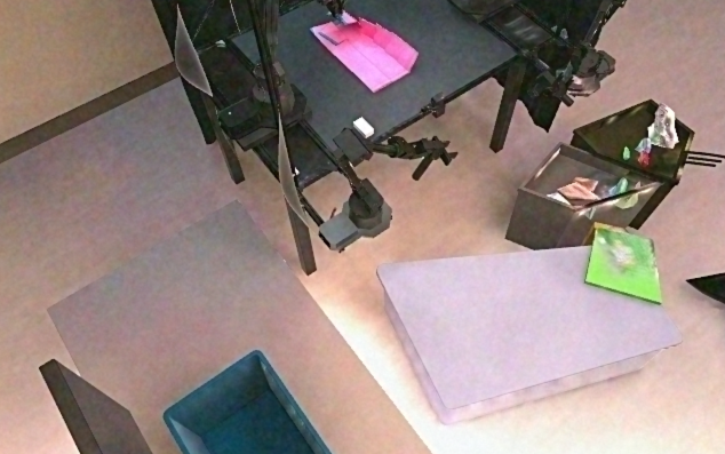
The distance of the storage box near 498,359 from the blue crate near 247,448 is about 3.1 ft.
Of the blue crate near 247,448 and the point at 79,435, the one nearer the lens is the point at 79,435.
The green box near 636,272 is at a depth of 7.2 ft.
From the camera, the storage box near 498,359 is more distant than the point at 294,393 by 1.5 ft.
Going straight from the green box near 636,272 to the point at 588,311 covers 0.8 ft.
From the lens, the point at 556,380 is about 6.7 ft away.
The nearer to the camera, of the point at 405,55 and the point at 70,9, is the point at 405,55.
